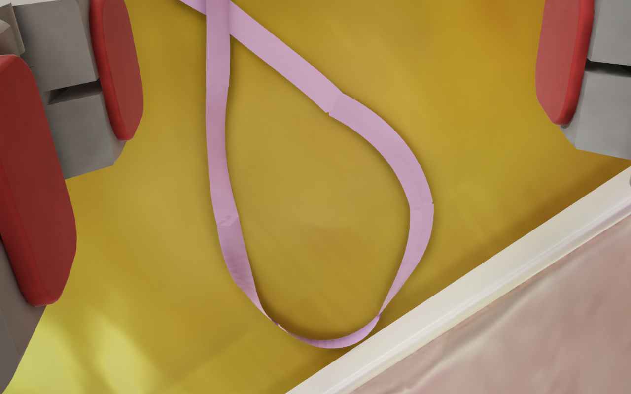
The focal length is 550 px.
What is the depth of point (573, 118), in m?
0.116
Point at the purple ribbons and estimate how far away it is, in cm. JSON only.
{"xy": [223, 13], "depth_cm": 19.6}
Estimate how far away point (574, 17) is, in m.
0.109
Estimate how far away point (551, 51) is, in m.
0.125
